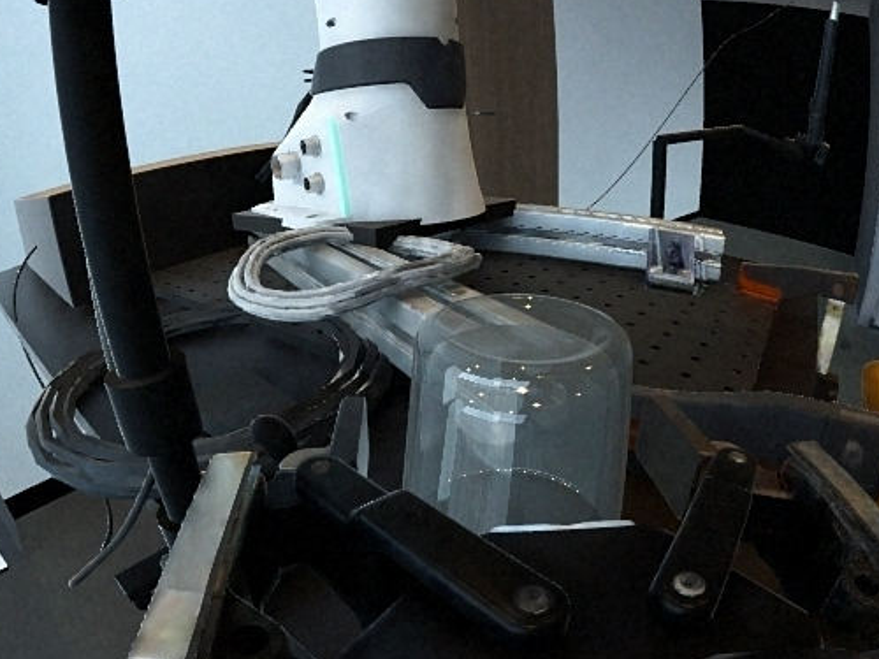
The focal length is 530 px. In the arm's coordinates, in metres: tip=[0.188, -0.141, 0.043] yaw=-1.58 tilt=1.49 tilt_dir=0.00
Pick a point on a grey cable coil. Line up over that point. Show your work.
Grey cable coil: pixel (252, 297)
Where the gripper would land: (495, 512)
Gap right in the picture ≈ -0.111 m
Gap up in the picture ≈ 0.111 m
Picture right, in the arm's axes = (cos(yaw), sin(yaw)) = (cos(-1.58), sin(-1.58)) = (-0.009, -1.000)
Picture up, in the arm's axes = (-sin(yaw), cos(yaw)) = (1.000, -0.009)
Move = gap right × picture right + gap up × picture up = -0.111 × (-0.009, -1.000) + 0.111 × (1.000, -0.009) = (0.112, 0.110) m
New position = tip + move = (0.188, -0.141) + (0.112, 0.110) = (0.300, -0.031) m
Length of the move = √(0.112² + 0.110²) = 0.157 m
Lined up before moving (within 0.02 m)? 0.157 ≥ 0.02, so no
